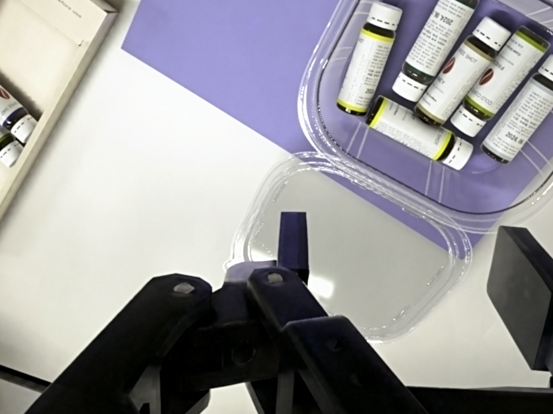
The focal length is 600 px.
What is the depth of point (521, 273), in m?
0.146
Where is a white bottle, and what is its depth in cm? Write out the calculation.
Location: (439, 32)
Endpoints: (424, 27), (454, 44)
Apparent span = sqrt((454 - 424)^2 + (44 - 27)^2) = 34 px
Real span ≈ 2.3 cm
Depth = focal length * real span / apparent span = 600 * 2.3 / 34 = 40.6 cm
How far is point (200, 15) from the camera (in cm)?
45.4
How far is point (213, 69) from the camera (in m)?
0.468
